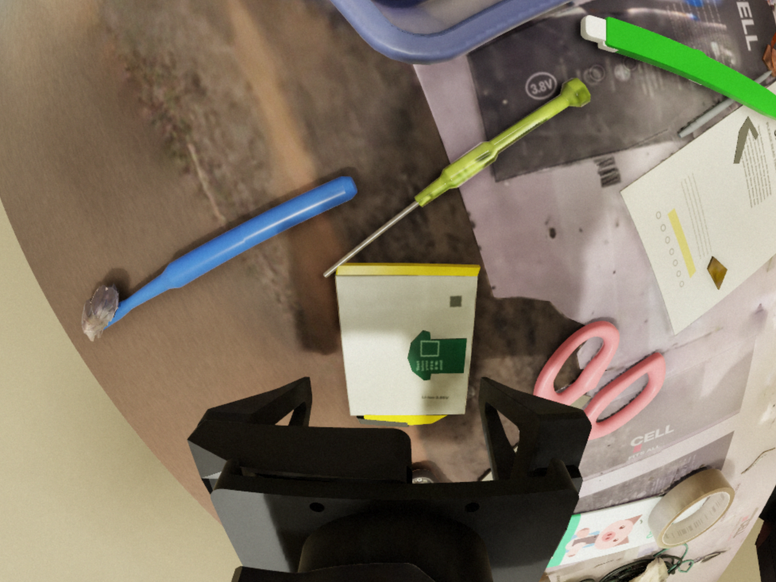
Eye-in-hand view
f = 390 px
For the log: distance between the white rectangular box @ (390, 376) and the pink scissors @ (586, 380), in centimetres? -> about 11.8 cm
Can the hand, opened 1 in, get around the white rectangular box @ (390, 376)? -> no
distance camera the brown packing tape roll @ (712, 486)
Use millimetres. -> about 249 mm
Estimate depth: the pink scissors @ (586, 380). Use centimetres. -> about 21.5 cm
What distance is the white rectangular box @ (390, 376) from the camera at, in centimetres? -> about 21.9 cm
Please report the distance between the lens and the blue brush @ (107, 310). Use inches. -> about 7.3 in
